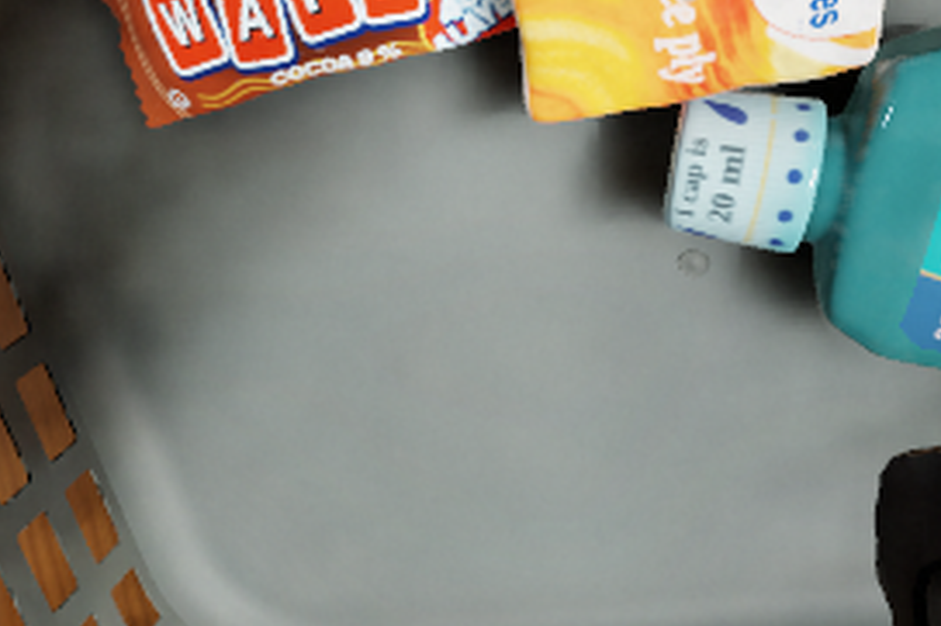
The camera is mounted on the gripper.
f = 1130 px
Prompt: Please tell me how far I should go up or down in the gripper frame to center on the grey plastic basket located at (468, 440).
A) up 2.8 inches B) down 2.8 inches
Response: B) down 2.8 inches

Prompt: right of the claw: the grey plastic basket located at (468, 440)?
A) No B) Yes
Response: B) Yes

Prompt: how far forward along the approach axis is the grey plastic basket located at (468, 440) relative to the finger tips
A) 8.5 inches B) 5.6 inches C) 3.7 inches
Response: A) 8.5 inches

